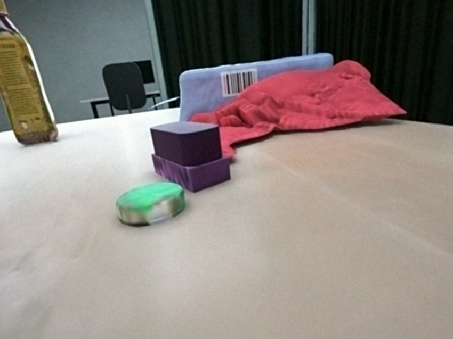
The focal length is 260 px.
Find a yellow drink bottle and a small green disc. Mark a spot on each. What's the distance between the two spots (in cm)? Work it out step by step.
Yellow drink bottle: pixel (13, 50), depth ≈ 38.3 cm
Small green disc: pixel (163, 205), depth ≈ 12.9 cm
Offset in the image plane ≈ 34.0 cm
Depth offset = 38.3 − 12.9 = 25.4 cm
Straight-line distance = √(offset in the image plane² + depth offset²) = √(34.0² + 25.4²) = 42.4 cm
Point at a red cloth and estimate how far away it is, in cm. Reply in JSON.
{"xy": [300, 104], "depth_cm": 29.4}
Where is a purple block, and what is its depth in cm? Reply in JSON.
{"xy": [201, 166], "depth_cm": 15.9}
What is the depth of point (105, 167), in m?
0.245
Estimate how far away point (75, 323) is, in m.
0.078
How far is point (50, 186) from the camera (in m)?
0.208
